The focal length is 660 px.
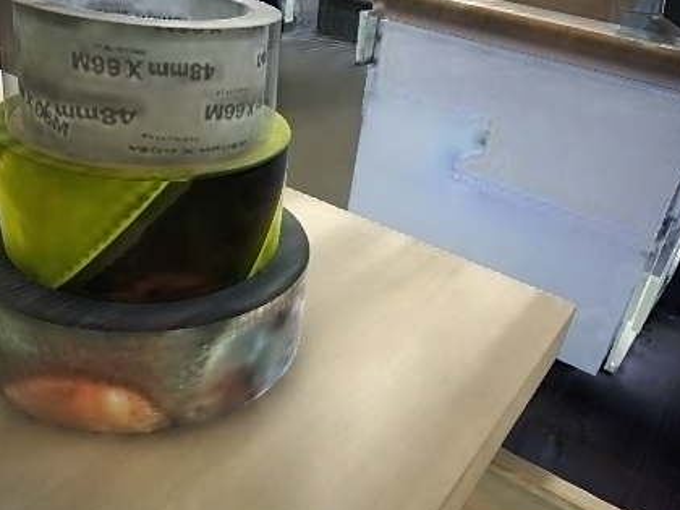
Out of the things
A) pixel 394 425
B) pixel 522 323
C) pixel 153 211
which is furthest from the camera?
pixel 522 323

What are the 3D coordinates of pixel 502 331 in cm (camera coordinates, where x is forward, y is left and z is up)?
(33.9, -8.5, -4.0)

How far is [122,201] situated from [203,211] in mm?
27

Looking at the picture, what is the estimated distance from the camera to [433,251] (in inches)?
16.01

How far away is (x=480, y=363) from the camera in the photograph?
0.313 metres

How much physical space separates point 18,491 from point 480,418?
0.577 feet

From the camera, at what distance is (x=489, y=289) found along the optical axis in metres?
0.375

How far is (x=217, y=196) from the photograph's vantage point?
23.0 cm

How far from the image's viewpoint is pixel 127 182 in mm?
215

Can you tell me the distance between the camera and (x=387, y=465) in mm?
250

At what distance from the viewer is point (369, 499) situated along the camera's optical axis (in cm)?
23.5

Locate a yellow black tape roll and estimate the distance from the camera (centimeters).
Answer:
[206, 250], 23.8 centimeters

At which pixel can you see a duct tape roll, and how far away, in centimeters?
(28,347), 23.4 centimeters

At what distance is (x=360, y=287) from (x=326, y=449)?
0.121m

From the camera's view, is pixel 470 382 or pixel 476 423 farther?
pixel 470 382

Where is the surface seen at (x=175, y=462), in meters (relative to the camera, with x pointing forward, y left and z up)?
(0.240, 0.059, -0.075)

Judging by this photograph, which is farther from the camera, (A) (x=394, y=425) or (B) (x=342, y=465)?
(A) (x=394, y=425)

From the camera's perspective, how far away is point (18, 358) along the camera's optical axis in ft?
0.783

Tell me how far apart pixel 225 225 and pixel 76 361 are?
0.069 meters
